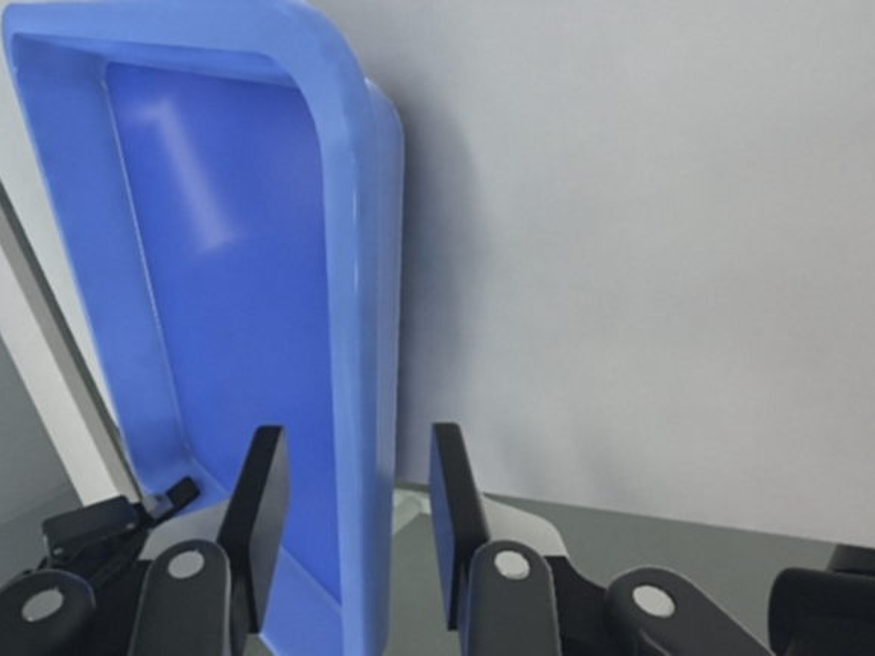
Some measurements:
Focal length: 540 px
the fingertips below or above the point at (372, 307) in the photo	Below.
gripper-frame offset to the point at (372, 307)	0.3 cm right, 2.0 cm up and 4.4 cm forward.
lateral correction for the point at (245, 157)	Left.
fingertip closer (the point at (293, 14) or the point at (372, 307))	The point at (372, 307).
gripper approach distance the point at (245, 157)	15.0 cm.
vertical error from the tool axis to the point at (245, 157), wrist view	5.2 cm up.
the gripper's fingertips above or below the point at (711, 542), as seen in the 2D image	Above.
